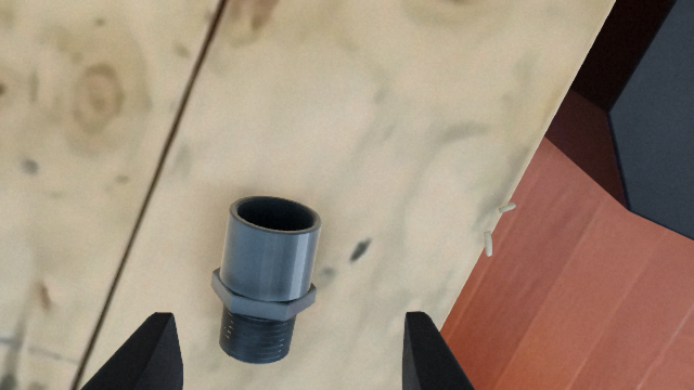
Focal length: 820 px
- nearer the camera? the surface at [640, 60] or the surface at [217, 287]
- The surface at [217, 287].
- the depth at the gray adapter at [278, 228]? Round it. Don't use digits.
- Twenty-four centimetres.
- Which is farther out, the surface at [231, 281] or the surface at [601, 89]?
- The surface at [601, 89].
- Give the depth of the surface at [146, 380] relative to the camera. Round it. Don't use digits.
- Ten centimetres.
- How far away from the viewer does the surface at [591, 104] sit? Round it. Don't use digits.
- Sixty-five centimetres.
- From this vantage point, how far off is the surface at [164, 381]? Round it. Don't use digits.
- Eleven centimetres.
